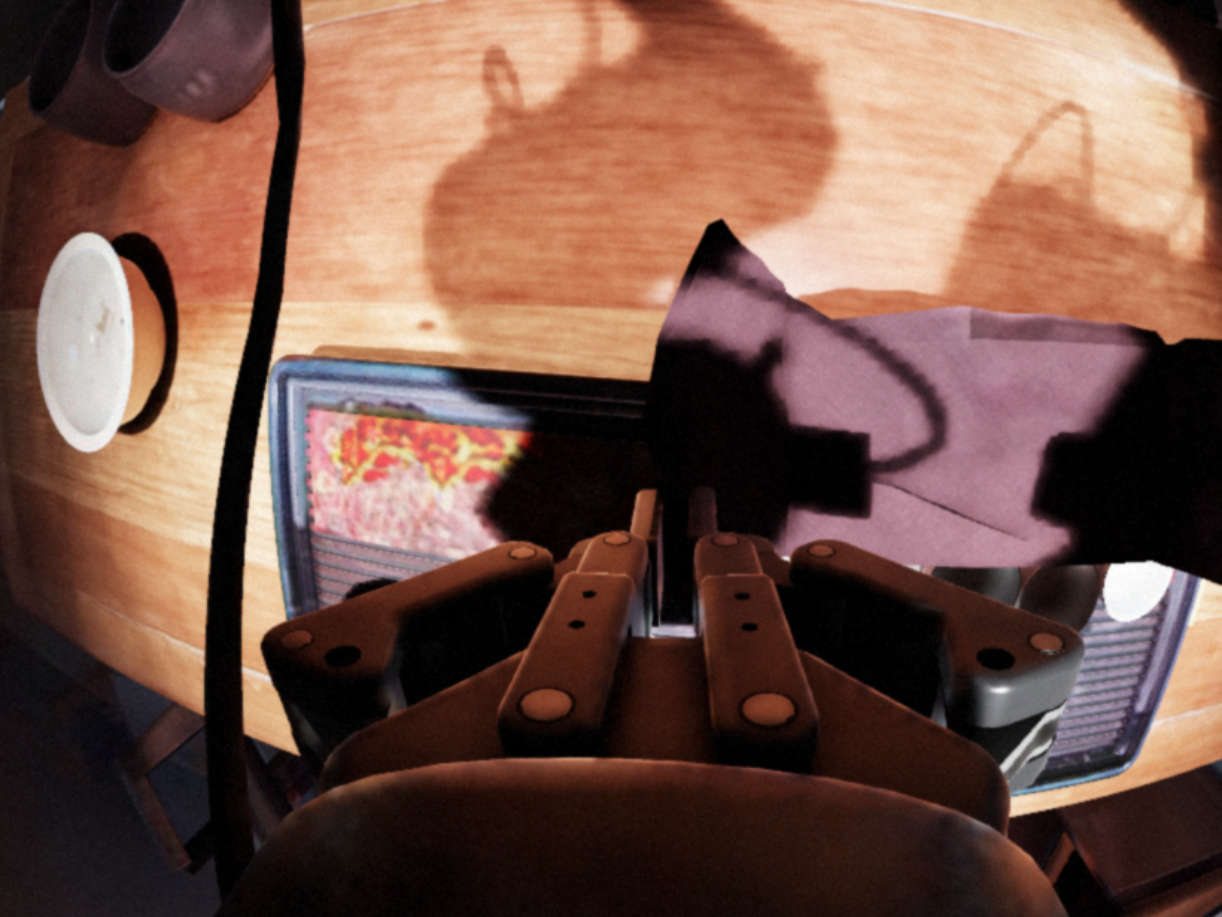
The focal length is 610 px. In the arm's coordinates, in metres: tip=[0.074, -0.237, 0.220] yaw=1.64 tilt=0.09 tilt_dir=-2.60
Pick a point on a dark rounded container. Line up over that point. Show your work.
Dark rounded container: pixel (190, 33)
Where the gripper would land: (693, 435)
Offset right in the picture ≈ -0.326 m
Offset up in the picture ≈ 0.257 m
Picture right, in the arm's axes = (cos(yaw), sin(yaw)) = (cos(1.64), sin(1.64)) = (-0.069, 0.998)
Picture up, in the arm's axes = (-sin(yaw), cos(yaw)) = (-0.998, -0.069)
Move = offset right * picture right + offset up * picture up = -0.326 * (-0.069, 0.998) + 0.257 * (-0.998, -0.069) = (-0.234, -0.343) m
Target = tip + move = (0.074, -0.237) + (-0.234, -0.343) = (-0.160, -0.580) m
Length of the move = sqrt((-0.234)^2 + (-0.343)^2) = 0.415 m
Already lined up (within 0.02 m)? 0.415 >= 0.02, so no
